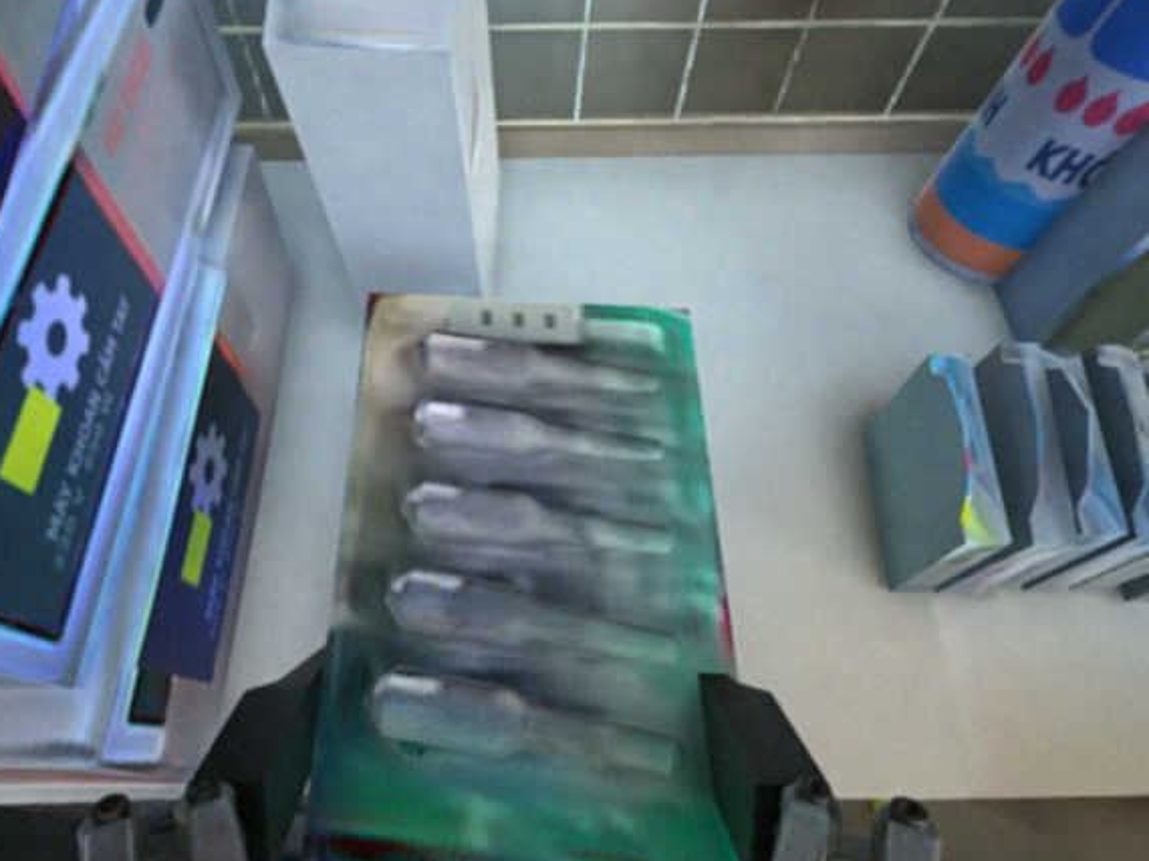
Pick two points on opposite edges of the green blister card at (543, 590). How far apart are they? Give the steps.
Physical size: about 9.4 cm
Opposite edges: (335, 567), (729, 611)
Size in pixels = sqrt((729 - 335)^2 + (611 - 567)^2) = 396 px
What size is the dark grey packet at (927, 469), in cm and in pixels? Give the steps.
Physical size: about 7.0 cm
Opposite edges: (907, 379), (952, 576)
Size in pixels = sqrt((952 - 907)^2 + (576 - 379)^2) = 202 px
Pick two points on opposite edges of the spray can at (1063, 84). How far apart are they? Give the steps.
Physical size: about 5.2 cm
Opposite edges: (1020, 53), (1133, 135)
Size in pixels = sqrt((1133 - 1020)^2 + (135 - 53)^2) = 140 px
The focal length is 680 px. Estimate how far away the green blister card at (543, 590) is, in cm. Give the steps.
Depth = focal length * physical size / size in pixels = 680 * 9.4 / 396 = 16.1 cm
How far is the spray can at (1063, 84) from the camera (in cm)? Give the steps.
Depth = focal length * physical size / size in pixels = 680 * 5.2 / 140 = 25.3 cm
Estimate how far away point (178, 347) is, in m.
0.215
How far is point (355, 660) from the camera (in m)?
0.156
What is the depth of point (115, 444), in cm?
18.0
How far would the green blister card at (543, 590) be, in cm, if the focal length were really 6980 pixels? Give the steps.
Depth = focal length * physical size / size in pixels = 6980 * 9.4 / 396 = 165.7 cm
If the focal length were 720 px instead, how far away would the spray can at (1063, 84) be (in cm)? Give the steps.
Depth = focal length * physical size / size in pixels = 720 * 5.2 / 140 = 26.7 cm
